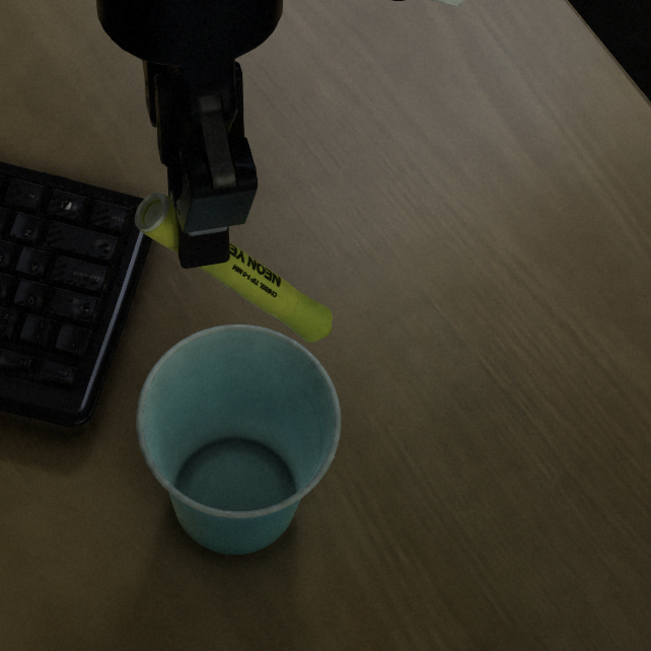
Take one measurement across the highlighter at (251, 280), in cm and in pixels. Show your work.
True size ≈ 1.7 cm
Edges: (241, 296), (262, 264)
Size in the image = √((262 - 241)² + (296 - 264)²) = 38 px
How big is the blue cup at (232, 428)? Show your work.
True size ≈ 10.6 cm
Edges: (175, 511), (294, 340)
Size in the image = √((294 - 175)² + (511 - 340)²) = 208 px
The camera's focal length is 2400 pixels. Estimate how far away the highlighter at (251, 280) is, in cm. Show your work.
Distance from the camera = focal length × true size / size in the image = 2400 × 1.7 / 38 = 107.4 cm
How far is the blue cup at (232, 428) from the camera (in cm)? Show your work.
Distance from the camera = focal length × true size / size in the image = 2400 × 10.6 / 208 = 122.3 cm
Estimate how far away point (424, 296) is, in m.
1.28
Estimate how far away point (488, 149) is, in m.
1.32
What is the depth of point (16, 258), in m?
1.26
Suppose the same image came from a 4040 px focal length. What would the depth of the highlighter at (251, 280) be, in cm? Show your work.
Distance from the camera = focal length × true size / size in the image = 4040 × 1.7 / 38 = 180.7 cm
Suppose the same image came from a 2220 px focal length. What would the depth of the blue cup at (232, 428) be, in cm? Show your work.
Distance from the camera = focal length × true size / size in the image = 2220 × 10.6 / 208 = 113.1 cm
